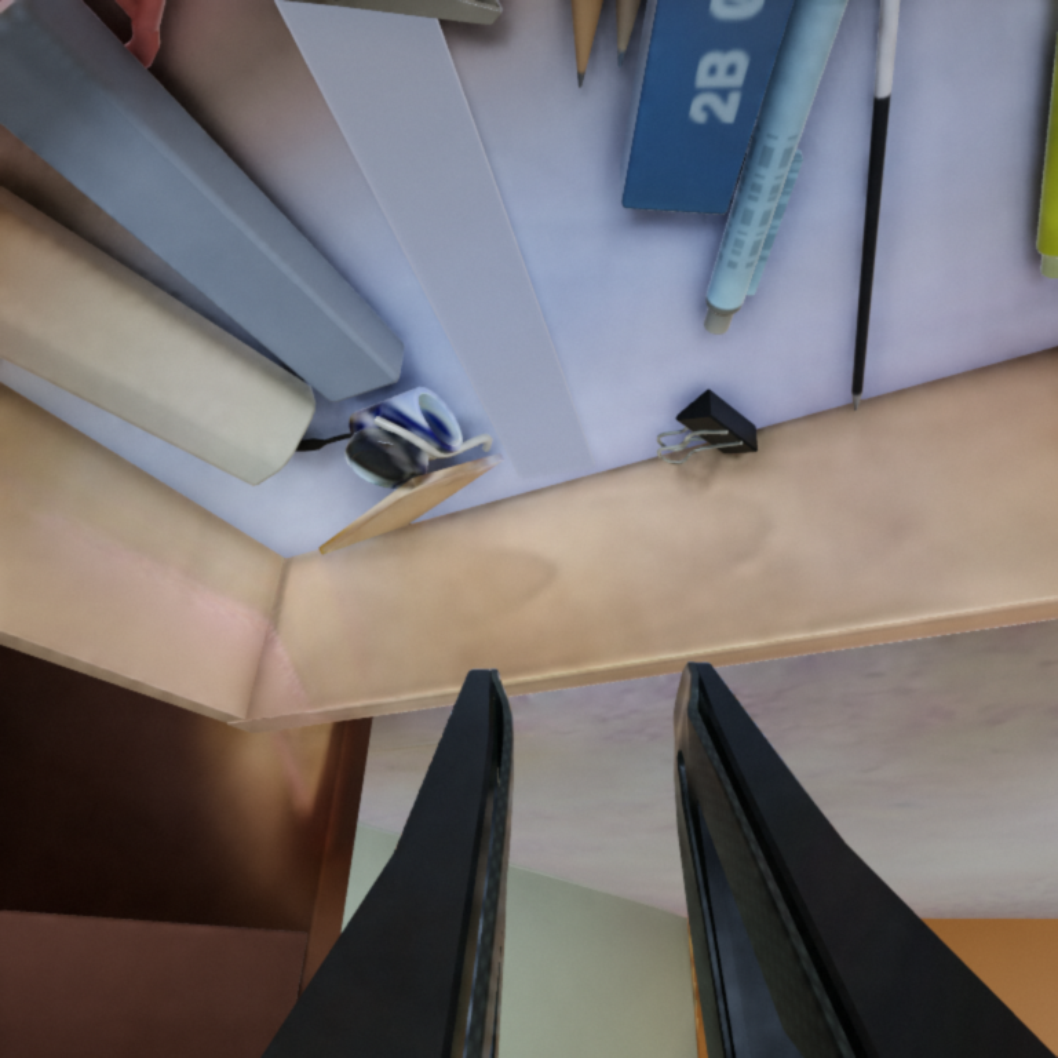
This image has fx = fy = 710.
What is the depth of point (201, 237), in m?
0.157
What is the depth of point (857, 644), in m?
0.199
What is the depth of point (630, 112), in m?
0.145
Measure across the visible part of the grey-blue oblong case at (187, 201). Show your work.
Physical span: about 2.8 cm
Edges: (143, 243), (232, 160)
Apparent span = sqrt((232 - 143)^2 + (243 - 160)^2) = 122 px
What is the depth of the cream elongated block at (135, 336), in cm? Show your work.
Physical span: about 3.5 cm
Edges: (92, 404), (165, 292)
Apparent span = sqrt((165 - 92)^2 + (404 - 292)^2) = 134 px
Depth = focal length * physical span / apparent span = 710 * 3.5 / 134 = 18.5 cm
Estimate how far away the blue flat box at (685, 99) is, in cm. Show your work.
Physical span: about 2.5 cm
Edges: (632, 91), (758, 112)
Apparent span = sqrt((758 - 632)^2 + (112 - 91)^2) = 128 px
Depth = focal length * physical span / apparent span = 710 * 2.5 / 128 = 13.9 cm
